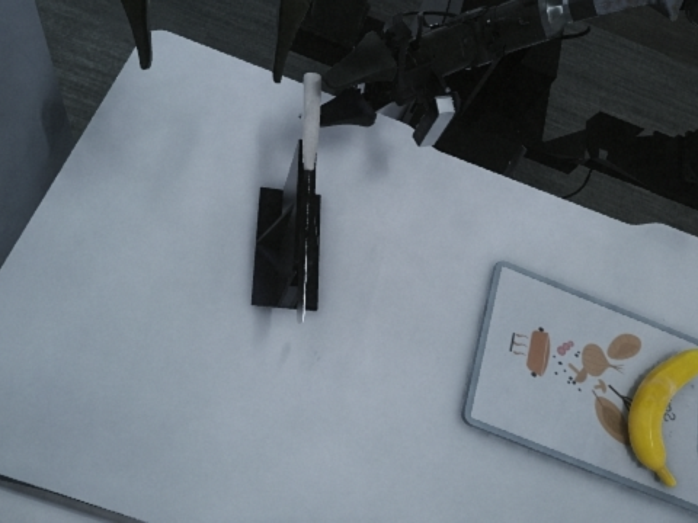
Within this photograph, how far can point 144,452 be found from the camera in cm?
60.3

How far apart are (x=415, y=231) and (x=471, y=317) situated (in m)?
0.133

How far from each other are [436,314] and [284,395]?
21.9cm

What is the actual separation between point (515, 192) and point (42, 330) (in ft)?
2.088

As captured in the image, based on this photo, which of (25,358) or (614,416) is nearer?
(25,358)

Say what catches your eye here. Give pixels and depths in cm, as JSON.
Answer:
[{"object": "black stand", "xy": [279, 284], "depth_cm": 68.7}, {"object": "yellow banana", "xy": [653, 392], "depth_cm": 73.1}]

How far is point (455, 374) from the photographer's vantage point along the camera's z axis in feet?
2.382

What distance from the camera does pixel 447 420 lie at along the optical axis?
700 mm

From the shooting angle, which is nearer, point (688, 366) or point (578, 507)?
point (578, 507)

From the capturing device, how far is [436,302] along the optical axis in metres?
0.758

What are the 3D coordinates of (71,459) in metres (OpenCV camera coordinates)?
(-0.277, 0.199, 0.583)

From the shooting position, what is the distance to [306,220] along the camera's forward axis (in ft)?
2.013

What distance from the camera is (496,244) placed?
32.15 inches

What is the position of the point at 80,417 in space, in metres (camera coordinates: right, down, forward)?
(-0.276, 0.161, 0.600)

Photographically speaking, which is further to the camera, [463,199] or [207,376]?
[463,199]

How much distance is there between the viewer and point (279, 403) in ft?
2.160

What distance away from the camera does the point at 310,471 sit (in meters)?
0.638

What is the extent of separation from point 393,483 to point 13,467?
389 millimetres
